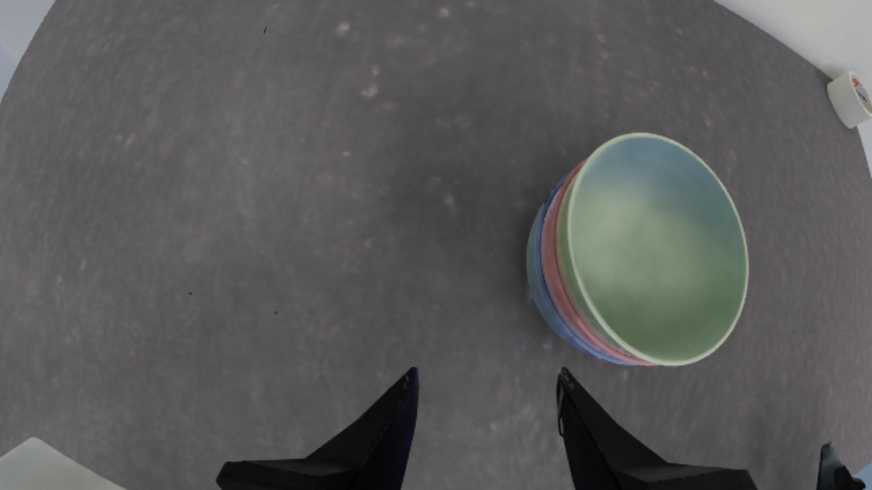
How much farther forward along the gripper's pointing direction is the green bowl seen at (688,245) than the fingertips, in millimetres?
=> About 157 mm, forward only.
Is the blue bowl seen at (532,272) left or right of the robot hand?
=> Right, I think.
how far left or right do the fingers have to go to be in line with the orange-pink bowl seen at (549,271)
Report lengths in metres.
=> 0.034 m to the right or so.
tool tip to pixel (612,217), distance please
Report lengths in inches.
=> About 7.7 in straight-line.
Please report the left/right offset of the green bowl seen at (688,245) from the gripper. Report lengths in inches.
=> Best guess: 6.0 in to the right.
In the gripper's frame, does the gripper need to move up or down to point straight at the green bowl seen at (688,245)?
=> Shift down.
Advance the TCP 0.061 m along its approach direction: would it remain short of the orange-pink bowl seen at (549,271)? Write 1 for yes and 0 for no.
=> 1
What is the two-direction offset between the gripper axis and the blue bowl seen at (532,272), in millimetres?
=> Shift 26 mm to the right and 16 mm down.
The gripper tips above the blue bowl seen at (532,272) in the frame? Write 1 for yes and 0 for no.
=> 0.
